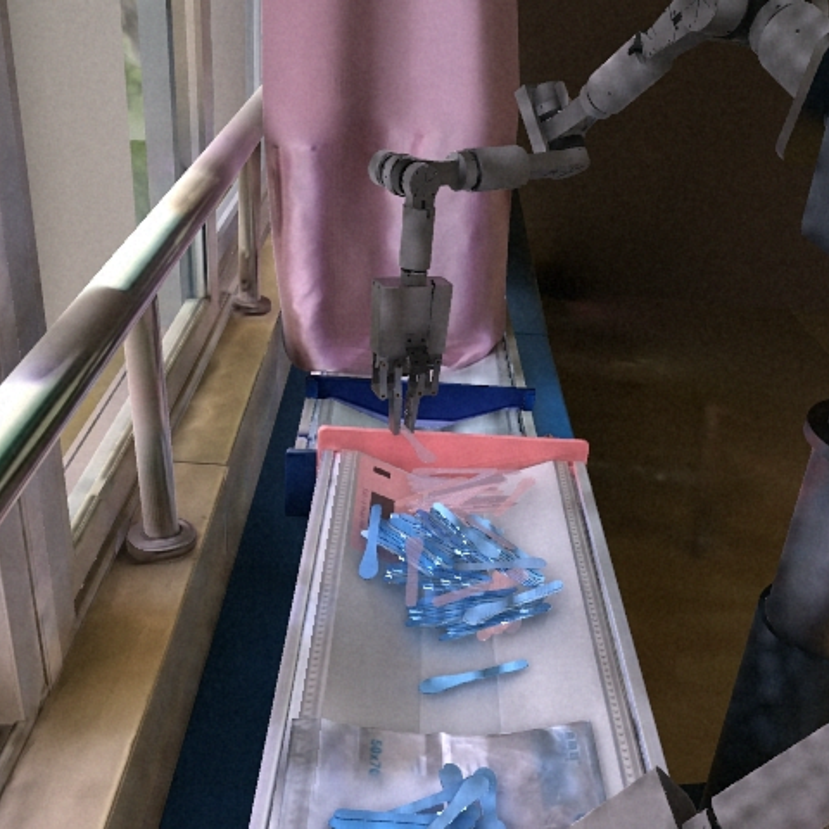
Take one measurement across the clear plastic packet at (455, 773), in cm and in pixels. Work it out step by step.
Real size: about 28.7 cm
Edge pixels: (284, 773), (600, 773)
Apparent size = 600 - 284 = 316 px
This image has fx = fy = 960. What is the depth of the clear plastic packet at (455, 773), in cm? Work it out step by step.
Depth = focal length * real size / apparent size = 960 * 28.7 / 316 = 87.2 cm
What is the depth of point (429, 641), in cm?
109.3
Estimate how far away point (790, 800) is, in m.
0.48
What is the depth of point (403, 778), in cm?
88.9
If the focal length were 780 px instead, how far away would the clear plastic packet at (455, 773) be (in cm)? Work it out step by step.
Depth = focal length * real size / apparent size = 780 * 28.7 / 316 = 70.8 cm
